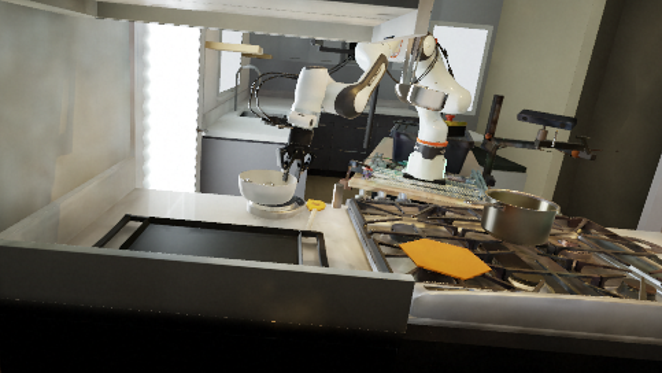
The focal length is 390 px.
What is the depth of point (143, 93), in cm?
135.8
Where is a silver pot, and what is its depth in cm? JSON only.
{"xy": [510, 211], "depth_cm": 98.5}
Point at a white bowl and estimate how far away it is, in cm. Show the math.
Pixel: (274, 196)
Opposite edges: (238, 186), (296, 186)
Apparent size = 296 − 238 = 58 px
Real size ≈ 16.7 cm
Depth = focal length × real size ÷ apparent size = 390 × 16.7 ÷ 58 = 112.3 cm
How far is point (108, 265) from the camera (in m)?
0.673
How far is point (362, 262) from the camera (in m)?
0.937
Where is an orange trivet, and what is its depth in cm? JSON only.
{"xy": [437, 262], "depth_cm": 85.5}
